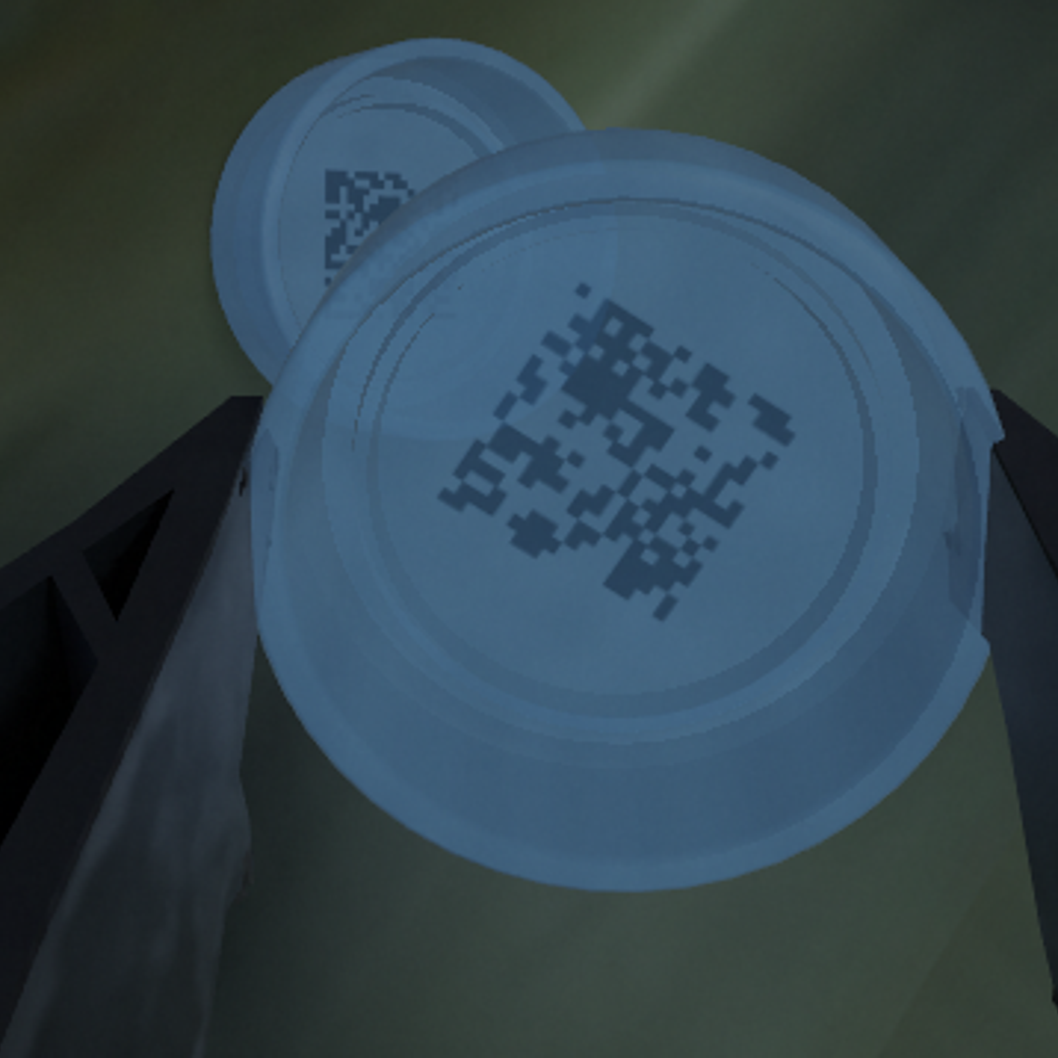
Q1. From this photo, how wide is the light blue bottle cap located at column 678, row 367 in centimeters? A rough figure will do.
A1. 3 cm.

